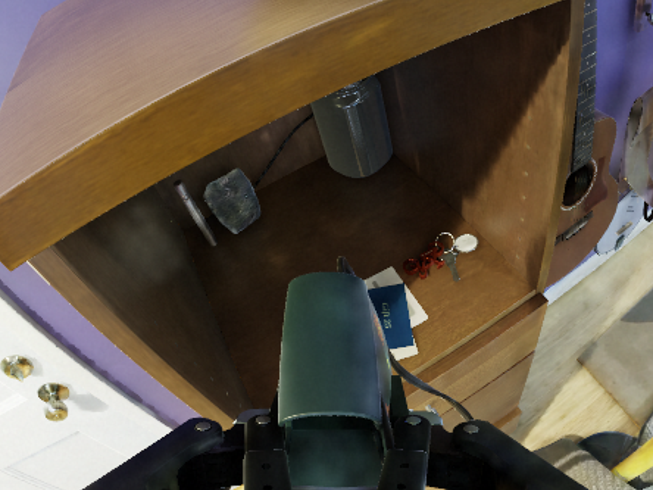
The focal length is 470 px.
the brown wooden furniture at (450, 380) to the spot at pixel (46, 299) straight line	63.1 centimeters.
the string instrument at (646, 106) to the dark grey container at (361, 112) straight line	80.8 centimeters.
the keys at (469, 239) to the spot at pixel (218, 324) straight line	32.8 centimeters.
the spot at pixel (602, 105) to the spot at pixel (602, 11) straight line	28.5 centimeters.
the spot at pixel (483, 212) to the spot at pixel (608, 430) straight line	124.0 centimeters.
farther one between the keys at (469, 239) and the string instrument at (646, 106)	The string instrument.
